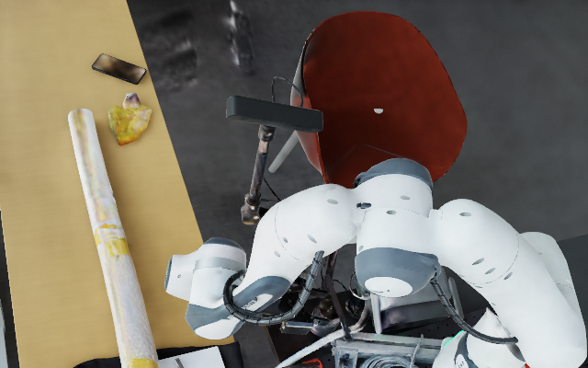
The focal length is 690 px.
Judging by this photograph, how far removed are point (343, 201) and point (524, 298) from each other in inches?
12.67

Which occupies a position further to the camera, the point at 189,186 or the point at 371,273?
the point at 189,186

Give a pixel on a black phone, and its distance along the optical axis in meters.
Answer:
(132, 74), 2.051 meters

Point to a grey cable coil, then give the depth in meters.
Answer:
[378,357], 1.455 meters

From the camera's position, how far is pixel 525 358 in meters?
1.115

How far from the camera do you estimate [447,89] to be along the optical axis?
2.523 meters

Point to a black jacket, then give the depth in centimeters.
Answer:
(230,352), 153.8 centimeters

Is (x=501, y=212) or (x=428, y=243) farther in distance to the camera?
(x=501, y=212)

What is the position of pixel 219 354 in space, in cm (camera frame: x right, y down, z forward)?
(-16.6, 37.8, 153.4)

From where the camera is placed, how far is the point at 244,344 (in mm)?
2401

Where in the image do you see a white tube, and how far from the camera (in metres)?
(141, 356), 1.430 metres

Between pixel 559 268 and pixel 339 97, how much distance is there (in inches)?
63.47

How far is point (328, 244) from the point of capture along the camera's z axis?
40.51 inches

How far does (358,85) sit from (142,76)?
94.1 centimetres

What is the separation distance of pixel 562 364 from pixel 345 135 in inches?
63.50

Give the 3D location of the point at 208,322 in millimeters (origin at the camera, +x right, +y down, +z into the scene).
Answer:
(-149, 240, 1201)

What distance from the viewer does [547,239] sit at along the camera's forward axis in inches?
47.25

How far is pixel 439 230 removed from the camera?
39.42 inches

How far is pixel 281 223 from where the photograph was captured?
3.478 ft

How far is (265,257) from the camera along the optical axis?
1.095m

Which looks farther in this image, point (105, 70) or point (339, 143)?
point (339, 143)
